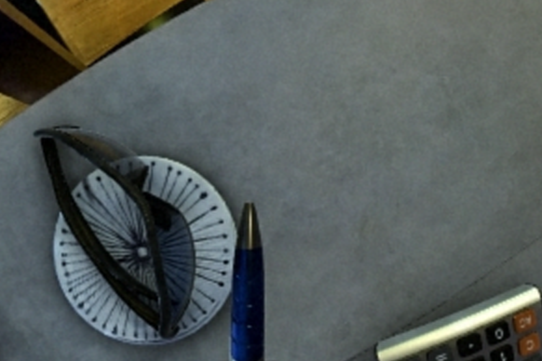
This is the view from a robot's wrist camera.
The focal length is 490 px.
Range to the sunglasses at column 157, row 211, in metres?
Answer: Depth: 0.23 m.
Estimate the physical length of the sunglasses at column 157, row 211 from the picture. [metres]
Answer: Best guess, 0.11 m.
